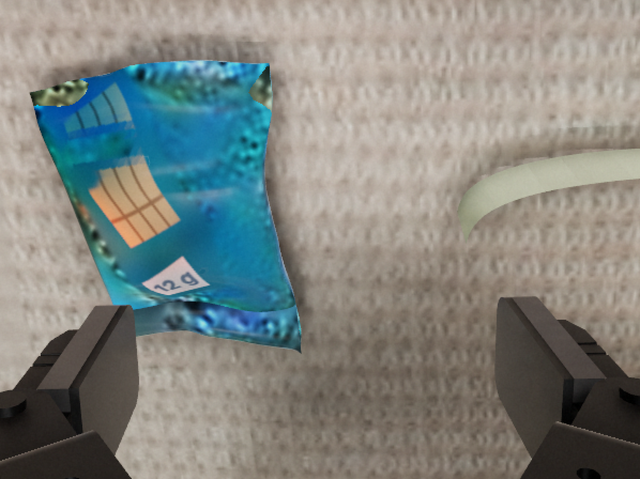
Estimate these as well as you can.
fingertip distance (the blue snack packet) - 6.4 cm.
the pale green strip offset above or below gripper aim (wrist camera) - Up 2.2 cm.
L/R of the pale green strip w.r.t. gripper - Right.
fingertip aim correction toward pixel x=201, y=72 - Left 2.9 cm and up 5.2 cm.
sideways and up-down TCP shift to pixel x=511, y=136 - Right 5.7 cm and up 3.3 cm.
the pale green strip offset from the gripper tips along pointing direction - 5.7 cm.
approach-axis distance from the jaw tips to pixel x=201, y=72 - 5.2 cm.
